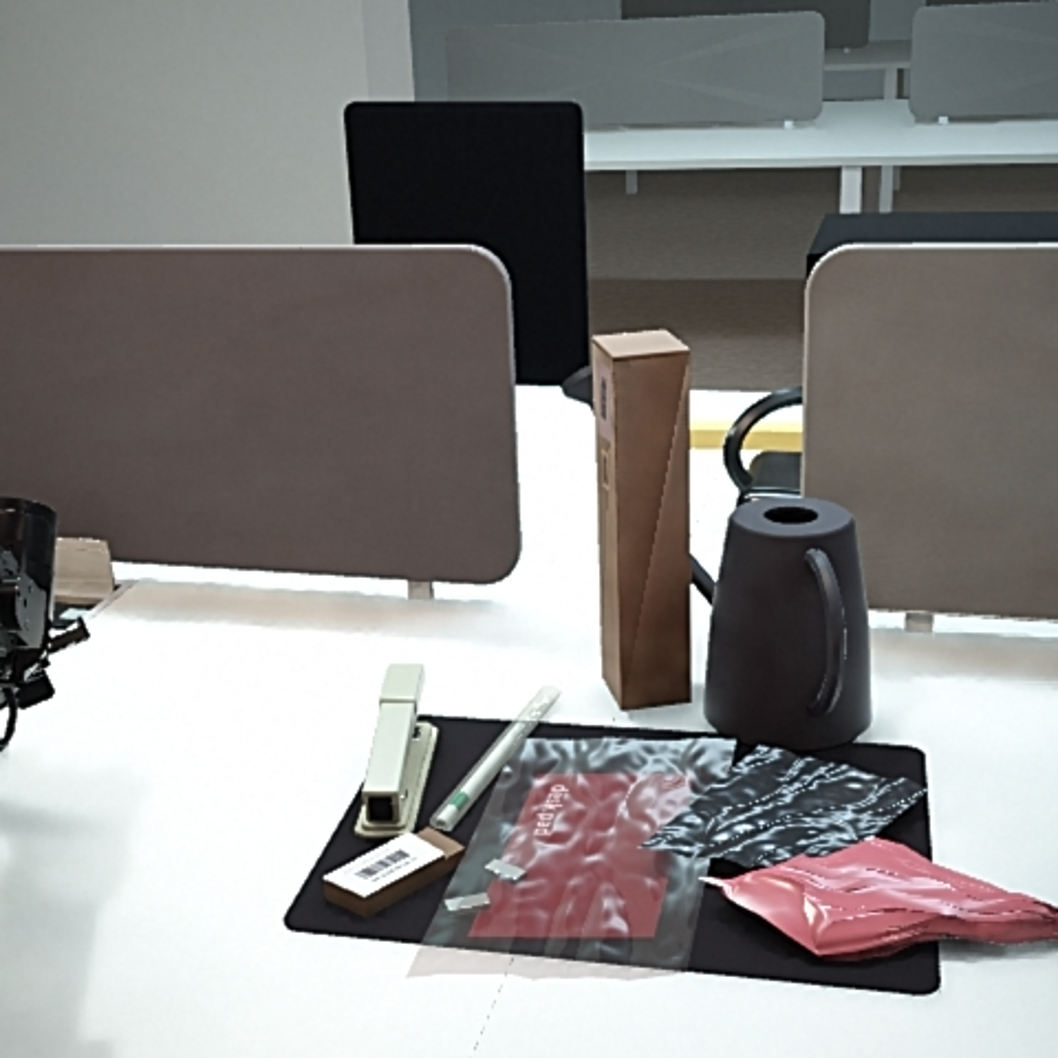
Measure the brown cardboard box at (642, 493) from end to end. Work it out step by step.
True size ≈ 29.4 cm
Edges: (640, 332), (646, 707)
Size in the image = √((646 - 640)² + (707 - 332)²) = 375 px
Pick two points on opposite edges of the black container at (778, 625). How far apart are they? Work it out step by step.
True size ≈ 11.7 cm
Edges: (707, 632), (868, 618)
Size in the image = √((868 - 707)² + (632 - 618)²) = 162 px
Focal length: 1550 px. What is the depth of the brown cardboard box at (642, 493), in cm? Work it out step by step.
Depth = focal length × true size / size in the image = 1550 × 29.4 / 375 = 121.5 cm
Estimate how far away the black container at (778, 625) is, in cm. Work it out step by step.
Depth = focal length × true size / size in the image = 1550 × 11.7 / 162 = 111.9 cm
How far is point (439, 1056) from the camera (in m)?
0.855
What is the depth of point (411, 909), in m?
0.983
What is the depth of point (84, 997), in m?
0.922
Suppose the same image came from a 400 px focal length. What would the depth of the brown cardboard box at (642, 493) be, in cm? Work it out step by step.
Depth = focal length × true size / size in the image = 400 × 29.4 / 375 = 31.4 cm
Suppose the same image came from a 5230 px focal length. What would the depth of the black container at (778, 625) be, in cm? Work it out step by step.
Depth = focal length × true size / size in the image = 5230 × 11.7 / 162 = 377.7 cm
